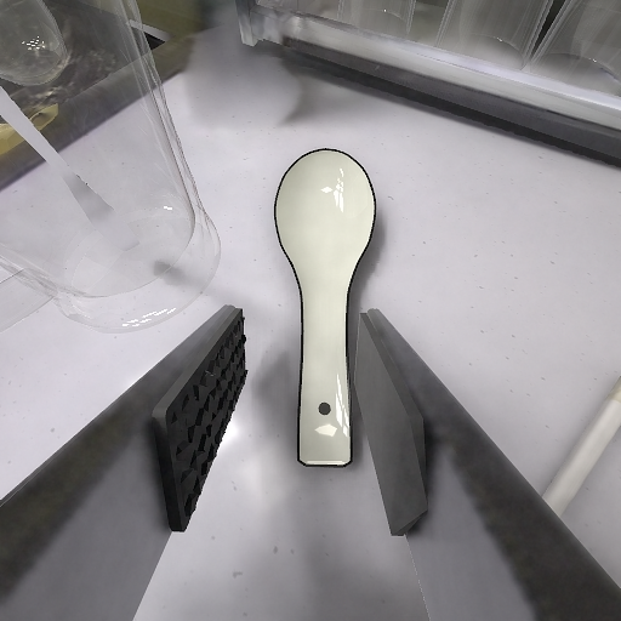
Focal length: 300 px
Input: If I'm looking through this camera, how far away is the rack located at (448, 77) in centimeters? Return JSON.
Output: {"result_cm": 16.4}
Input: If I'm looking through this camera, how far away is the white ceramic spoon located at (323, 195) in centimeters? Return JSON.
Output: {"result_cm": 13.9}
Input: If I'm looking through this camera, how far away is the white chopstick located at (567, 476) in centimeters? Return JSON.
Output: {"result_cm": 9.1}
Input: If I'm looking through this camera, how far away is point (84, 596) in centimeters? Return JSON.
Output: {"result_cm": 3.0}
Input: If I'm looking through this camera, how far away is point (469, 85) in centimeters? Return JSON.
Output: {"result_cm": 16.2}
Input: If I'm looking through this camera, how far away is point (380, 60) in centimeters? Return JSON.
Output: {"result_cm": 17.5}
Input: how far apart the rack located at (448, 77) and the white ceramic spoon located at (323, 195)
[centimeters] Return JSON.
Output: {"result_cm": 10.7}
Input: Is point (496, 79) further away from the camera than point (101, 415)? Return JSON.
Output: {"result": true}
